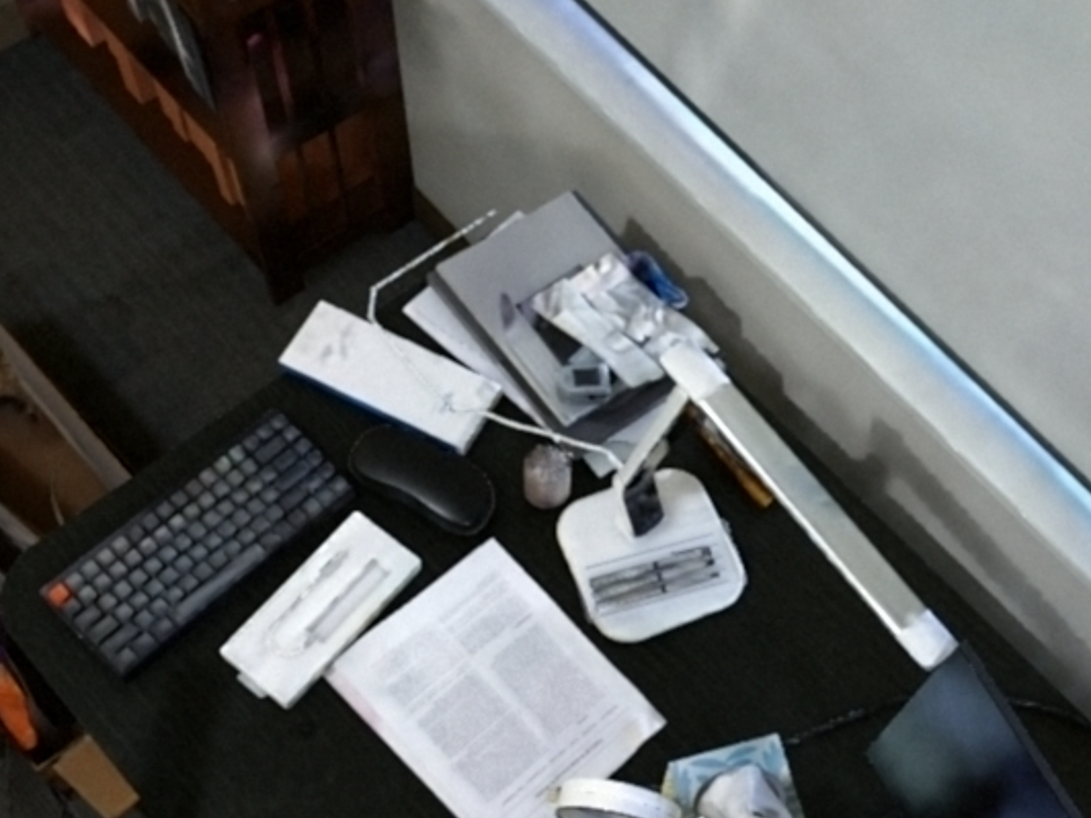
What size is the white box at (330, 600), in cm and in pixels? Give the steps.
True span ≈ 21.3 cm
Edges: (247, 686), (391, 538)
Apparent span = √((391 - 247)² + (686 - 538)²) = 206 px
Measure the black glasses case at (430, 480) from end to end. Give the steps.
True span ≈ 17.0 cm
Edges: (357, 441), (491, 513)
Apparent span = √((491 - 357)² + (513 - 441)²) = 152 px
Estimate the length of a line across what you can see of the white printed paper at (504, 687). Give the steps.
True span ≈ 22.5 cm
Edges: (415, 772), (571, 624)
Apparent span = √((571 - 415)² + (772 - 624)²) = 215 px
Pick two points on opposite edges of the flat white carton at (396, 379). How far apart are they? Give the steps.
True span ≈ 24.2 cm
Edges: (299, 333), (484, 422)
Apparent span = √((484 - 299)² + (422 - 333)²) = 205 px
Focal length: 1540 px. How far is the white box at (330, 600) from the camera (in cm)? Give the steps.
Depth = focal length × true span / apparent span = 1540 × 21.3 / 206 = 159.2 cm
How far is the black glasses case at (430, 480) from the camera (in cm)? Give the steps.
Depth = focal length × true span / apparent span = 1540 × 17.0 / 152 = 172.2 cm
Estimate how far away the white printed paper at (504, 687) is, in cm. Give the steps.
Depth = focal length × true span / apparent span = 1540 × 22.5 / 215 = 161.2 cm
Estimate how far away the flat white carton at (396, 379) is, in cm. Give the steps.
Depth = focal length × true span / apparent span = 1540 × 24.2 / 205 = 181.8 cm
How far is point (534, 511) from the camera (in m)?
1.727
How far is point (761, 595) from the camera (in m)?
1.709
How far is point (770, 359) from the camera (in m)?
2.015
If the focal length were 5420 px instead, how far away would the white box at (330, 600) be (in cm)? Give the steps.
Depth = focal length × true span / apparent span = 5420 × 21.3 / 206 = 560.4 cm
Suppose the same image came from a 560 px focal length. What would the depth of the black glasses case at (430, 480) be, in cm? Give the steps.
Depth = focal length × true span / apparent span = 560 × 17.0 / 152 = 62.6 cm
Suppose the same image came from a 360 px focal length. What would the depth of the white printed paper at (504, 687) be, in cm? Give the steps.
Depth = focal length × true span / apparent span = 360 × 22.5 / 215 = 37.7 cm
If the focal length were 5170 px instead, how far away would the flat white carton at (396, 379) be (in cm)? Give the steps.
Depth = focal length × true span / apparent span = 5170 × 24.2 / 205 = 610.3 cm
